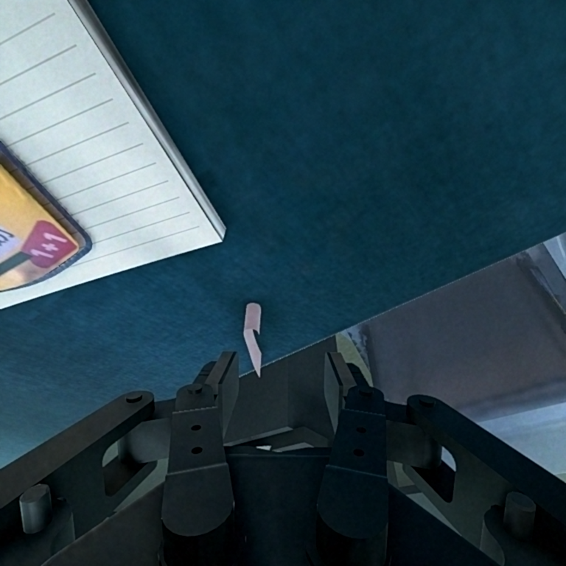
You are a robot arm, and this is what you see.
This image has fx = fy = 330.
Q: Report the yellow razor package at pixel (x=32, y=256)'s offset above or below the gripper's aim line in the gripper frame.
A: 2.1 inches up.
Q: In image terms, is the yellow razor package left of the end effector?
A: Yes.
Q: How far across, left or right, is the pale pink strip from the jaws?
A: 0.8 inches to the left.
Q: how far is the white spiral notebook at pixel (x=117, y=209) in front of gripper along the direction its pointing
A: 0.3 inches.
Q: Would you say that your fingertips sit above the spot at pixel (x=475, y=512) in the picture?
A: Yes.
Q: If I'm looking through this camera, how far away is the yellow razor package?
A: 6.3 inches.
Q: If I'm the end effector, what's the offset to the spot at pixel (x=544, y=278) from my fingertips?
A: 10.9 inches to the right, 0.7 inches up and 8.0 inches forward.
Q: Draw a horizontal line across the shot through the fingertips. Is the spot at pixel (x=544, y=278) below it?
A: No.
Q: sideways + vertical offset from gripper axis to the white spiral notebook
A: 2.9 inches to the left and 3.0 inches up.
